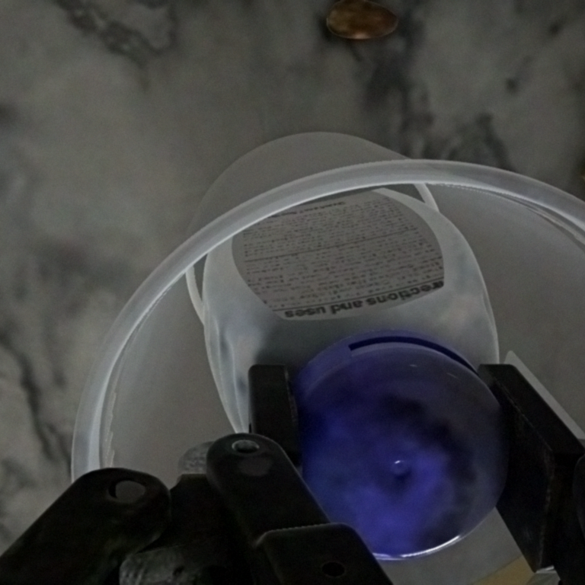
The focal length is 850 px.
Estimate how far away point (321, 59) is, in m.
0.260
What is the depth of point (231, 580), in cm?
11.8
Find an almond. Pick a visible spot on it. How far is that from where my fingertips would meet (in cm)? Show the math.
Where the fingertips would meet: at (376, 405), depth: about 16.8 cm
Almond: at (341, 15), depth: about 24.9 cm
Ahead = object depth - fingertip depth = 24.9 - 16.8 = 8.1 cm
Right of the fingertips: about 0.5 cm
Down from the fingertips: about -10.3 cm
Distance = sqrt(ahead^2 + right^2 + down^2) = sqrt(8.1^2 + 0.5^2 + (-10.3)^2) = 13.1 cm
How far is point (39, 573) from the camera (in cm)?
9.7
